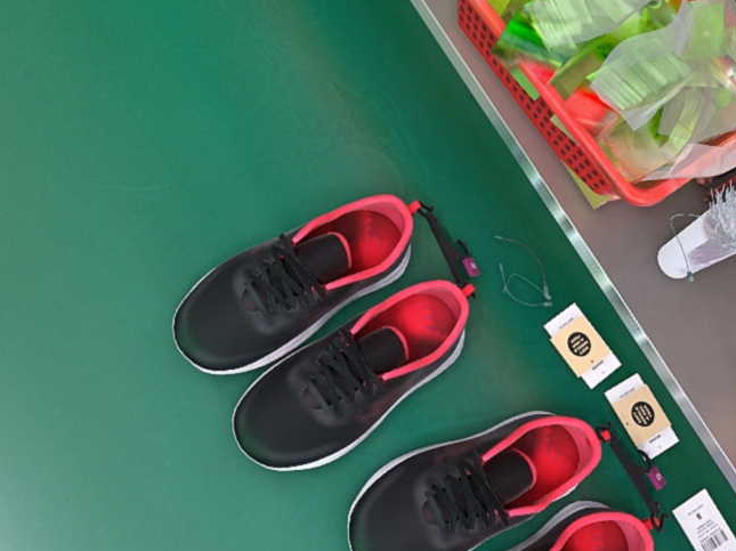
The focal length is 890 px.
**What distance separates the point at (647, 385) from the camera?
(A) 92.7 cm
(B) 203.7 cm**
(A) 92.7 cm

**Measure the point at (317, 208) to the point at (26, 107), straight line.
(A) 14.8 cm
(B) 29.7 cm**
(B) 29.7 cm

**What's the camera depth reading for the point at (55, 124)?
(A) 49.2 cm
(B) 27.7 cm
(C) 87.3 cm**
(C) 87.3 cm

**Work out how far the point at (485, 49) is from the camera's viewpoint.
(A) 50.5 cm
(B) 96.5 cm
(C) 13.9 cm
(D) 26.5 cm**
(B) 96.5 cm

